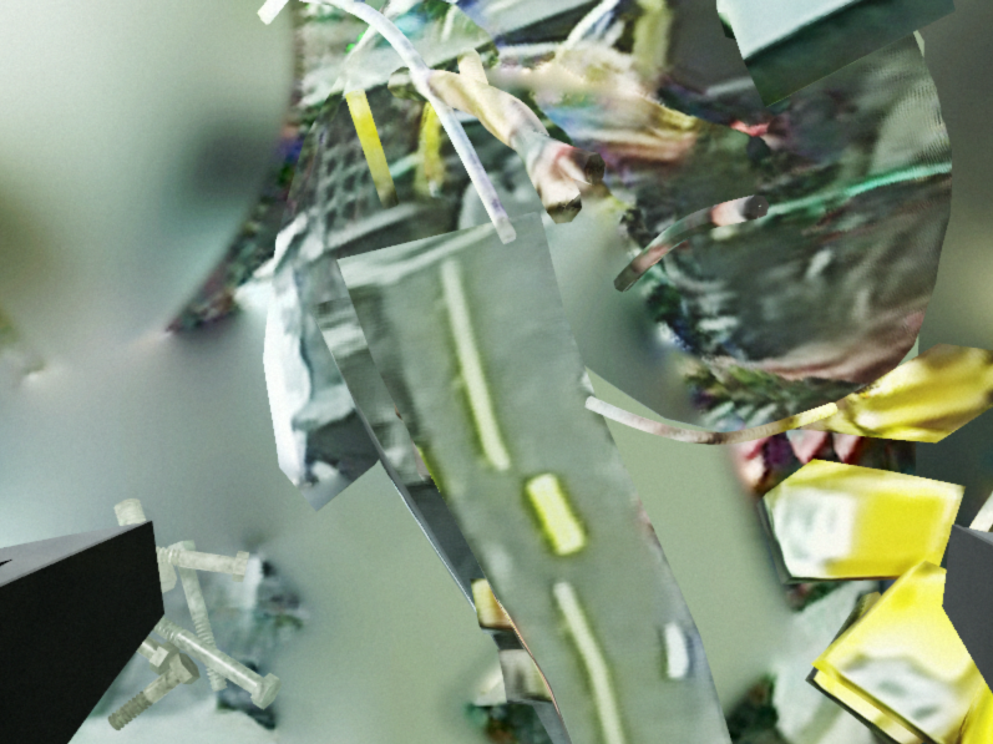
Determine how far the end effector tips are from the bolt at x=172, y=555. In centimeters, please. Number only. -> 23.3
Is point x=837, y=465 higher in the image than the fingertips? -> yes
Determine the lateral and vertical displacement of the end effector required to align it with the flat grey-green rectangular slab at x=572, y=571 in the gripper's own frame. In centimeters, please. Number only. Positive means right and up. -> (0.2, -4.8)
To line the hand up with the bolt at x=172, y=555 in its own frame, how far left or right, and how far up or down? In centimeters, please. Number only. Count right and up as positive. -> (-12.1, -8.2)
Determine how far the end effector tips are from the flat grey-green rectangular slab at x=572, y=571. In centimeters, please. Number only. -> 11.5
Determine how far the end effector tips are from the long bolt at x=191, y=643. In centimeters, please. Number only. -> 22.9
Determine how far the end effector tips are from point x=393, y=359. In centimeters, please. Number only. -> 12.7
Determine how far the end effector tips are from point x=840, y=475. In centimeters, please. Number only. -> 14.8
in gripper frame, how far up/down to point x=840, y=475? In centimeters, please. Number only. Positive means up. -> -3.4
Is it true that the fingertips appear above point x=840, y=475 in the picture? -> no
